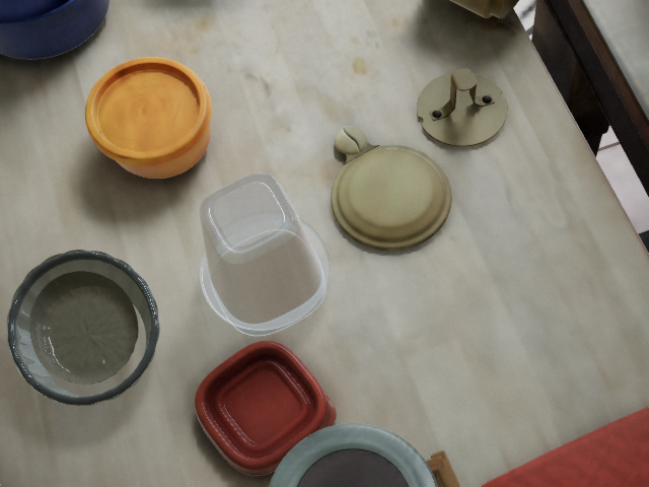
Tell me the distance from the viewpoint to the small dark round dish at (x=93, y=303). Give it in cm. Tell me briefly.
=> Looks like 64.1 cm.
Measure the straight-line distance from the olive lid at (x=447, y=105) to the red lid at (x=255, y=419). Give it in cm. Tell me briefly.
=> Straight line: 23.8 cm.
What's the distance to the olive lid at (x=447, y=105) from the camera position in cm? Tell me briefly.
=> Roughly 69.3 cm from the viewpoint.
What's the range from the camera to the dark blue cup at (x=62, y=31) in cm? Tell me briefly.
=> About 71.6 cm.
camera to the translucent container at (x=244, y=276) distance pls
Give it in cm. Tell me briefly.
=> Somewhere near 58.0 cm.
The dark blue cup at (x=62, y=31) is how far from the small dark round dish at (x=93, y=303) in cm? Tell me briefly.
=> Somewhere around 19.5 cm.
